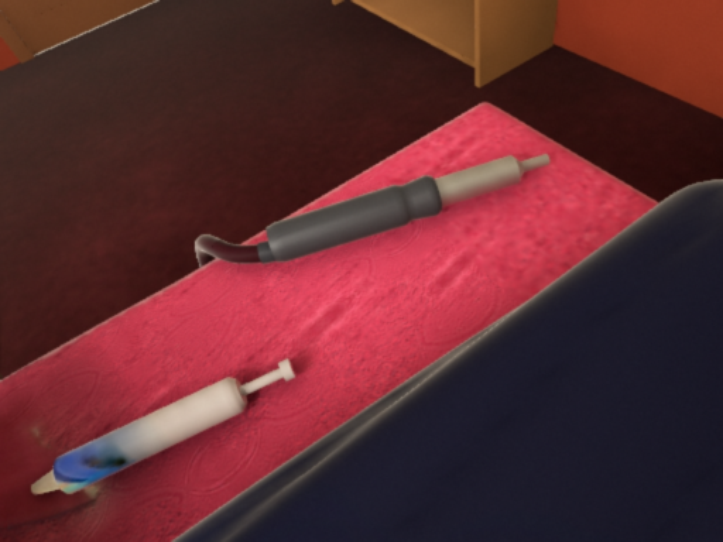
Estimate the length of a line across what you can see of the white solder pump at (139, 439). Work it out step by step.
Actual size ≈ 15.6 cm
Opposite edges: (31, 491), (292, 367)
Size in the image = sqrt((292 - 31)^2 + (491 - 367)^2) = 289 px
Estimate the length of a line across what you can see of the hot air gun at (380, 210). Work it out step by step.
Actual size ≈ 21.6 cm
Opposite edges: (257, 249), (549, 158)
Size in the image = sqrt((549 - 257)^2 + (249 - 158)^2) = 306 px
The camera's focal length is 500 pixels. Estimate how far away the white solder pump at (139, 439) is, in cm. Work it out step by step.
Depth = focal length * actual size / size in the image = 500 * 15.6 / 289 = 27.0 cm
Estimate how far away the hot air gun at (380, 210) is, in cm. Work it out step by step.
Depth = focal length * actual size / size in the image = 500 * 21.6 / 306 = 35.3 cm
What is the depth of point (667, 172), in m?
1.328
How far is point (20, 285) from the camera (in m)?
1.525
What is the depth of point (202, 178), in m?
1.684
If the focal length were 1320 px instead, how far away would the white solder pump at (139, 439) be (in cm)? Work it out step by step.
Depth = focal length * actual size / size in the image = 1320 * 15.6 / 289 = 71.3 cm
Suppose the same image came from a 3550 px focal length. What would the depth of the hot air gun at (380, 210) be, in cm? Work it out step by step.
Depth = focal length * actual size / size in the image = 3550 * 21.6 / 306 = 250.6 cm
